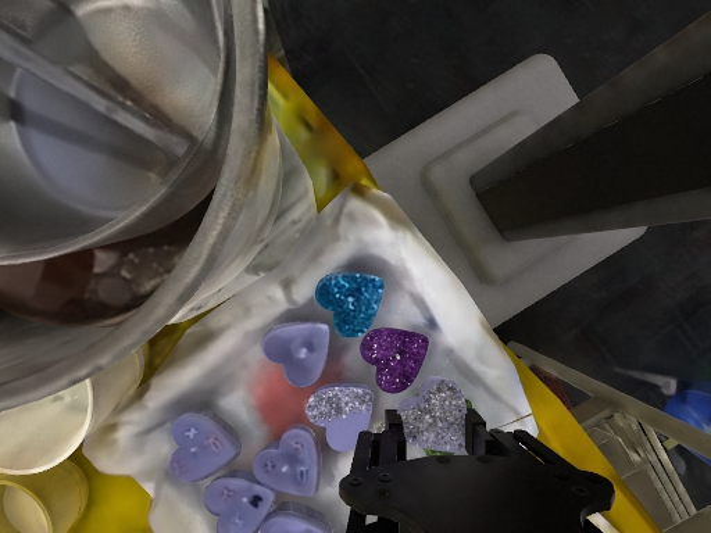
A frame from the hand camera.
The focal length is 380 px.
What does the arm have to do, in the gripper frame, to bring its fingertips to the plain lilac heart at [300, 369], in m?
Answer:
In the end effector's own frame, reaching the plain lilac heart at [300, 369] takes a move of 0.068 metres left, 0.025 metres up and 0.017 metres forward.
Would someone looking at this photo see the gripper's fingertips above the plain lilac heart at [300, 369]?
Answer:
No.
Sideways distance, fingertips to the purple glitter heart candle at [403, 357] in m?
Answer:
Should be 0.011 metres left.
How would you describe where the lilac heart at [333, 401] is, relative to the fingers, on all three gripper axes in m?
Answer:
Travel 0.049 metres left, 0.007 metres up and 0.017 metres forward.
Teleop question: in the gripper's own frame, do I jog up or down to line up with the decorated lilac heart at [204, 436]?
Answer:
In the gripper's frame, pointing straight at the decorated lilac heart at [204, 436] requires the gripper to move down.
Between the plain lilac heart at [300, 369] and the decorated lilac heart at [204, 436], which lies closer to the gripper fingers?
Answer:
My pick is the plain lilac heart.
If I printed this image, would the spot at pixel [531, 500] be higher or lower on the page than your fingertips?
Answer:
The spot at pixel [531, 500] is lower in the image.
